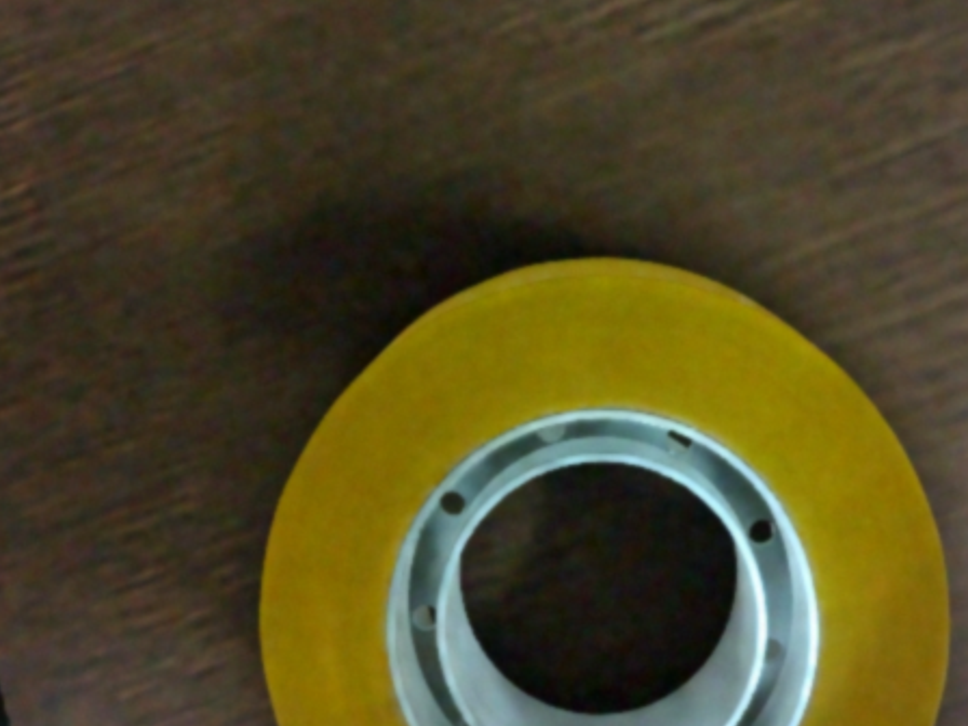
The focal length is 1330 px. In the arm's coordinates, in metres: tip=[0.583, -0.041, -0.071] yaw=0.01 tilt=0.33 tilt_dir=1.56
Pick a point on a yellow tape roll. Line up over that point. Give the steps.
Yellow tape roll: at (565, 333)
Where the gripper would land: (595, 612)
Error right in the image ~ -0.002 m
Error up in the image ~ 0.029 m
Image right, in the arm's axes = (cos(yaw), sin(yaw)) = (cos(0.01), sin(0.01)) = (1.000, 0.010)
Image up, in the arm's axes = (-sin(yaw), cos(yaw)) = (-0.010, 1.000)
Move = error right * image right + error up * image up = -0.002 * (1.000, 0.010) + 0.029 * (-0.010, 1.000) = (-0.002, 0.029) m
New position = tip + move = (0.583, -0.041) + (-0.002, 0.029) = (0.581, -0.012) m
Length of the move = sqrt((-0.002)**2 + 0.029**2) = 0.029 m
Lined up before the move (within 0.02 m)? 0.029 >= 0.02, so no
